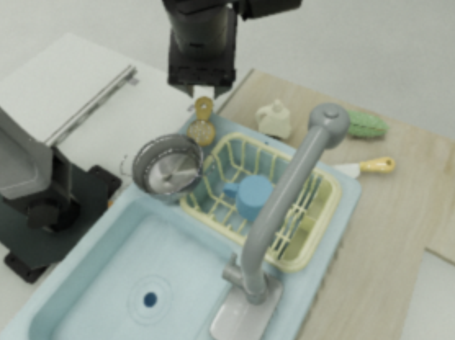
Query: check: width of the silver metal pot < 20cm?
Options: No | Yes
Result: Yes
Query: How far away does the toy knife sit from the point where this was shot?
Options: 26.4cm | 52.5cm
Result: 52.5cm
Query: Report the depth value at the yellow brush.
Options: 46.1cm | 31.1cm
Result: 46.1cm
